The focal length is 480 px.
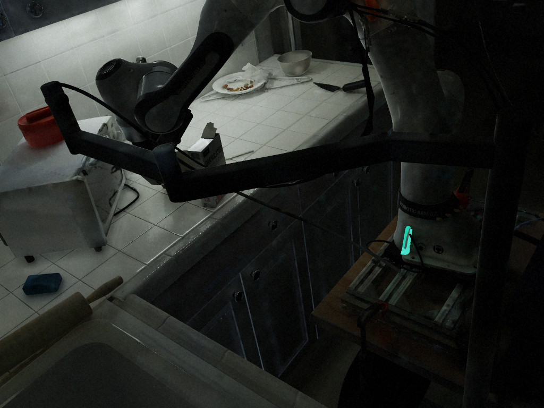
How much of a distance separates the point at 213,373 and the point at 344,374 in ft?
3.76

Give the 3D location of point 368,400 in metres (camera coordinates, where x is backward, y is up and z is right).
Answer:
(-1.081, -0.439, 0.217)

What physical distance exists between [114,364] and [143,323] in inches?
3.69

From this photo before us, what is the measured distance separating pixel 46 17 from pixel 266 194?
0.66 m

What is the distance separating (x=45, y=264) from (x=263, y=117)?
2.738ft

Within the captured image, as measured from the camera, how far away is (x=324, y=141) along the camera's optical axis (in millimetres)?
1470

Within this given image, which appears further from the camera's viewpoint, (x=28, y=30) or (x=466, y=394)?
(x=28, y=30)

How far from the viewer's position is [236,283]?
133.0 cm

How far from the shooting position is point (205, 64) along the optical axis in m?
0.93

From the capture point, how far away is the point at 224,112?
5.642ft

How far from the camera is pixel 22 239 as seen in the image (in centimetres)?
112.2

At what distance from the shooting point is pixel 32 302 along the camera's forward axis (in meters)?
1.04

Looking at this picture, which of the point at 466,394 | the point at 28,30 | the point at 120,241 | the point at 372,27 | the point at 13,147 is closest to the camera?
the point at 466,394

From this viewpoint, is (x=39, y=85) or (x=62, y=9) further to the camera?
(x=39, y=85)

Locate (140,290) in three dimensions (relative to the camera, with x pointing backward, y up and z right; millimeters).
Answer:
(-1035, -185, -282)

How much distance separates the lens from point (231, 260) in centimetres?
128.5

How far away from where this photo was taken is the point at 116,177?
4.230ft
